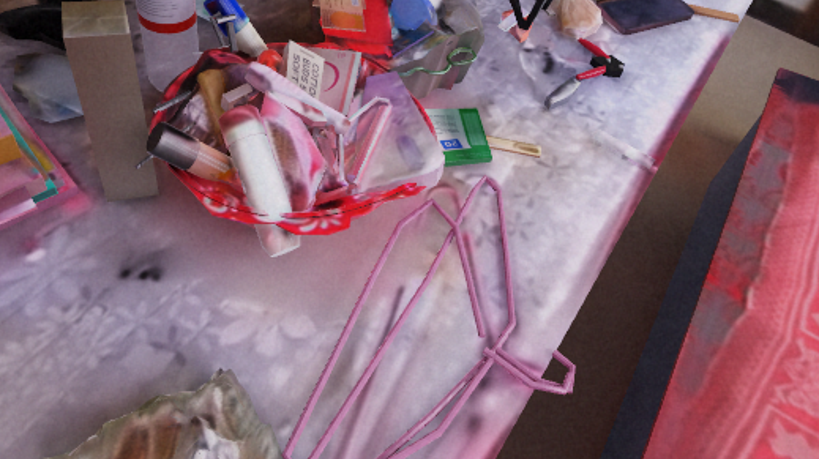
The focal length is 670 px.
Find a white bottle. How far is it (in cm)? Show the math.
Position in the image: (264, 186)
Edges: (246, 137), (273, 220)
Size in pixels = √((273 − 246)² + (220 − 137)²) = 87 px
True size ≈ 8.4 cm
Depth = focal length × true size ÷ size in pixels = 670 × 8.4 ÷ 87 = 64.7 cm
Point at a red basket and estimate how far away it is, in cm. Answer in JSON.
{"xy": [237, 207], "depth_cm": 62.0}
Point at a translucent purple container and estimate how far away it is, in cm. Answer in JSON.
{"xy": [414, 147], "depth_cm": 69.8}
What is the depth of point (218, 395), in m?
0.548
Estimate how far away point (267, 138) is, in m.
0.651
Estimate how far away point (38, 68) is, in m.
0.797
